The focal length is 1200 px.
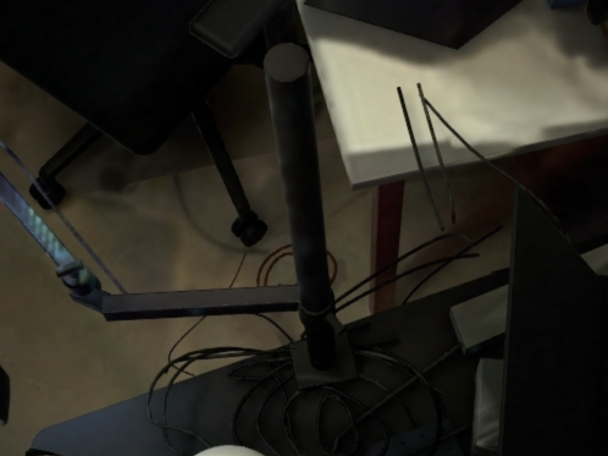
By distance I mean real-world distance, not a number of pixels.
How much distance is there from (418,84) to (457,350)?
36.1cm

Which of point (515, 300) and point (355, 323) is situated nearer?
point (515, 300)

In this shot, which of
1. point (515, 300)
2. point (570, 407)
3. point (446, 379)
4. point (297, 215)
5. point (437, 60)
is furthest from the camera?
point (437, 60)

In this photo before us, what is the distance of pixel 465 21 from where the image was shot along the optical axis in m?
1.72

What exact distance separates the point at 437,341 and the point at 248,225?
0.92m

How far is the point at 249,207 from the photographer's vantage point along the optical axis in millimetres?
2333

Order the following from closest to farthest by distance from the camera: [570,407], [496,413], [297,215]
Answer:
[297,215] < [570,407] < [496,413]

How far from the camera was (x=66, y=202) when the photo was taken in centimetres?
246.3

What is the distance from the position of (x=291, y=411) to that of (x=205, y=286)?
2.973 feet

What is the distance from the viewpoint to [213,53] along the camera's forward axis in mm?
2003

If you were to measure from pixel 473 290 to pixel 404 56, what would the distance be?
364 mm

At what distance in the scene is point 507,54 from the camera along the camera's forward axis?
1.70m

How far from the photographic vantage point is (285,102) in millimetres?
904

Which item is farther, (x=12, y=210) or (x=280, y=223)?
(x=280, y=223)

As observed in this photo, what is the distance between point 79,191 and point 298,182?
1.52m

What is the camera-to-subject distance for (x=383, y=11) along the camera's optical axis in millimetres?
1732

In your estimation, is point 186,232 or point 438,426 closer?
point 438,426

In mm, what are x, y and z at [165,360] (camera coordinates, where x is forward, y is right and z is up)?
(2318, -267, -254)

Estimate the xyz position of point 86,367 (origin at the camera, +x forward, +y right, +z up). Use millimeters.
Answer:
(2318, -420, -268)

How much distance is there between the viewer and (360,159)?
5.385 ft

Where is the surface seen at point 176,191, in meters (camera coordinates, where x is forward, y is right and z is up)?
(2.462, -0.261, 0.075)

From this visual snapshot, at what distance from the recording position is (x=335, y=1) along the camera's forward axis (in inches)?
68.59

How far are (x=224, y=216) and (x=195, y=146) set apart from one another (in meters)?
0.17
